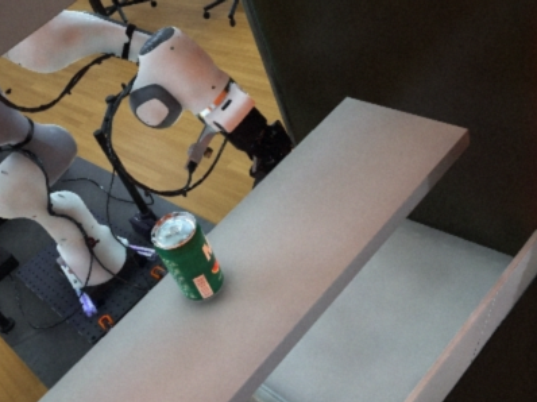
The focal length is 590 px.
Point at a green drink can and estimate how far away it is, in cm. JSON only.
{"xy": [186, 248], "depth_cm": 63.9}
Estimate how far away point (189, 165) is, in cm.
102.8
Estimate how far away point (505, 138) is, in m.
1.003
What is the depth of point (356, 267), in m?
0.692
